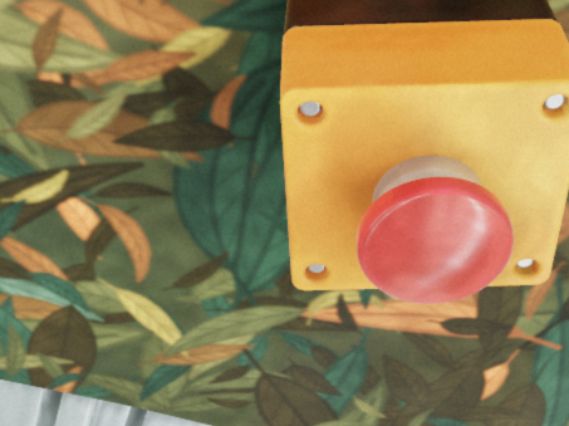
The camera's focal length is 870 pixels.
the point at <124, 123> to the orange box near <455, 76> straight line - 0.128 m
the orange box near <455, 76> camera range - 0.213 m
the point at <124, 123> camera distance - 0.297 m
extra depth of the point at <138, 63> over the point at <480, 47> - 0.059 m
sensor-to-point at <521, 83> distance - 0.210 m
distance from camera to the point at <64, 68> - 0.284 m
the point at <135, 30> depth - 0.274 m
